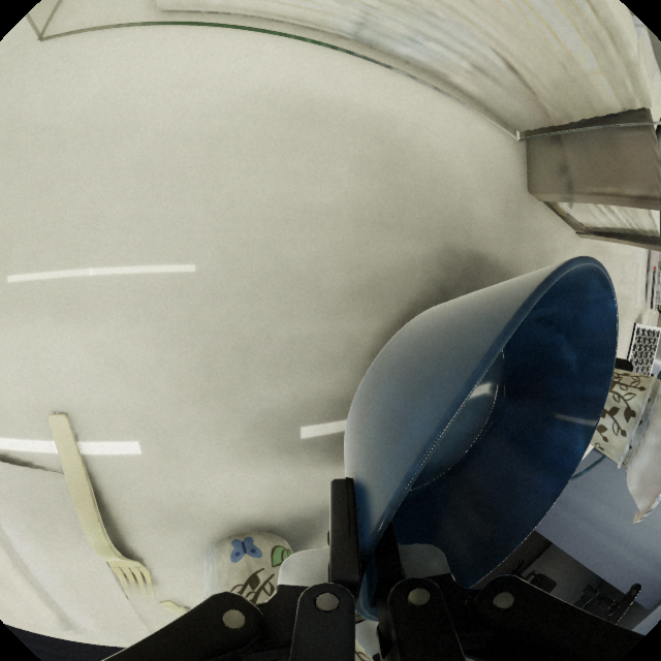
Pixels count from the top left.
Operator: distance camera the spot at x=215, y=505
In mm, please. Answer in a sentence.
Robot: Relative to the camera, the spot at x=215, y=505 sits at a depth of 137 mm.
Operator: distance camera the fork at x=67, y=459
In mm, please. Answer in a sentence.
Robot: Relative to the camera, the fork at x=67, y=459 sits at a depth of 96 mm.
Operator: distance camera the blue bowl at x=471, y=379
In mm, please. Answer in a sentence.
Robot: Relative to the camera, the blue bowl at x=471, y=379 sits at a depth of 54 mm.
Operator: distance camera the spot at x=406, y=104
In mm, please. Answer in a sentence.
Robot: Relative to the camera, the spot at x=406, y=104 sits at a depth of 127 mm.
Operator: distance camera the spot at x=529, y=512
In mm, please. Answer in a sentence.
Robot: Relative to the camera, the spot at x=529, y=512 sits at a depth of 139 mm.
